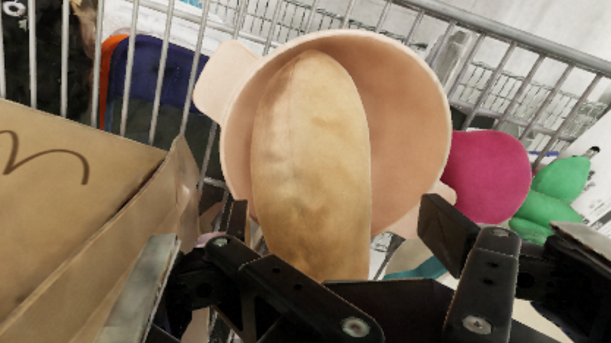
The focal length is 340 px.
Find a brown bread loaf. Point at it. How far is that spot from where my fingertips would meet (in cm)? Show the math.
Where the fingertips would meet: pixel (331, 207), depth: about 17.3 cm
Brown bread loaf: pixel (315, 159), depth: about 16.0 cm
Forward = object depth - fingertip depth = 16.0 - 17.3 = -1.3 cm
Right of the fingertips: about -0.9 cm
Down from the fingertips: about -2.3 cm
Distance = sqrt(forward^2 + right^2 + down^2) = sqrt((-1.3)^2 + (-0.9)^2 + (-2.3)^2) = 2.8 cm
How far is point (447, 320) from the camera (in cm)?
7.5
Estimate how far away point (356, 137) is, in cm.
16.7
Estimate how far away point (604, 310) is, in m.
0.093
